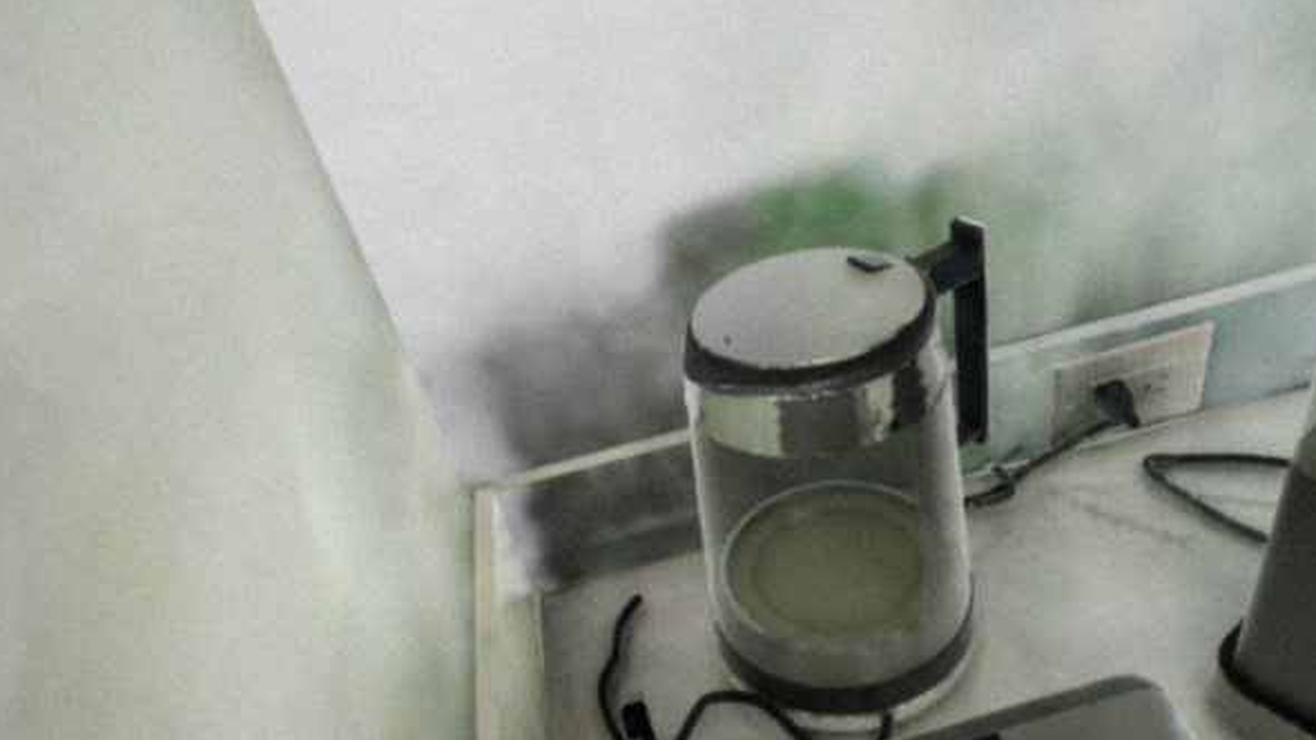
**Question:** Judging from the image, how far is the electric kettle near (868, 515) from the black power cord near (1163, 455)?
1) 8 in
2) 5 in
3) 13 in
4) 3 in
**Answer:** 3

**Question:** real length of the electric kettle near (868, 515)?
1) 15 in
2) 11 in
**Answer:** 2

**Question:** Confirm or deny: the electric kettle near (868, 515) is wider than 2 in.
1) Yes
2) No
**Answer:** 1

